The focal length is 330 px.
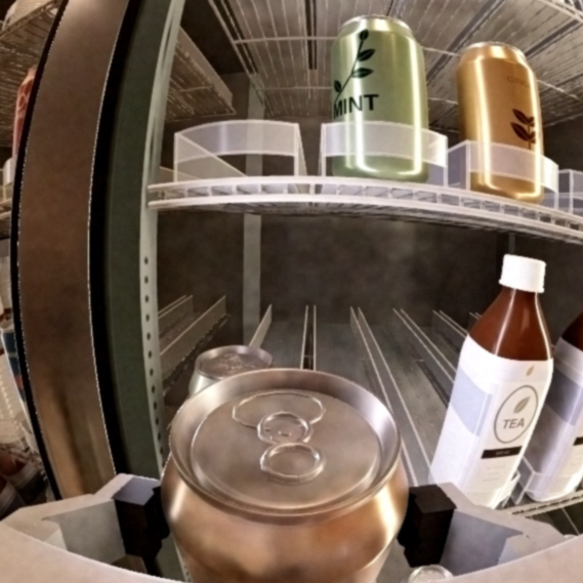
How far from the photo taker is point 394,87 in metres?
0.167

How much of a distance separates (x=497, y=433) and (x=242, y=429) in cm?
18.8

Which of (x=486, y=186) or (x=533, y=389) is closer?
(x=533, y=389)

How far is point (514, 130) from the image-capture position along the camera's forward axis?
6.49 inches

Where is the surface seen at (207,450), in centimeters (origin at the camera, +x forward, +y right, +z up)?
(6.6, -1.9, -3.5)

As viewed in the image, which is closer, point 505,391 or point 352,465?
point 352,465

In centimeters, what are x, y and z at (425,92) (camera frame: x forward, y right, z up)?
(17.9, 8.8, 13.4)

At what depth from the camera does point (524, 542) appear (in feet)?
0.125

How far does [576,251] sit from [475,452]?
49.7 cm

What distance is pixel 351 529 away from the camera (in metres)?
0.049

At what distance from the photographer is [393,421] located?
0.071m

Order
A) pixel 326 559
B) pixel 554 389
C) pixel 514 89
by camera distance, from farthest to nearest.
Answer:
1. pixel 554 389
2. pixel 514 89
3. pixel 326 559

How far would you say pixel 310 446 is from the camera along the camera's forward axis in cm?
6.6

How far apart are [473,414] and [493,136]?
0.603 feet

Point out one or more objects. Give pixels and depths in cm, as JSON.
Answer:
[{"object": "orange can", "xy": [302, 518], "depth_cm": 4.5}, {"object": "gold can", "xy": [497, 114], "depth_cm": 16.8}, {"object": "green can", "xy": [392, 78], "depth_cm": 16.5}, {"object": "tea bottle", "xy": [511, 389], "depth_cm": 16.6}]

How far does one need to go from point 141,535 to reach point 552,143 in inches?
30.70

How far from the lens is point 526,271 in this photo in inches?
6.57

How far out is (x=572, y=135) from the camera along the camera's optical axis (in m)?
0.403
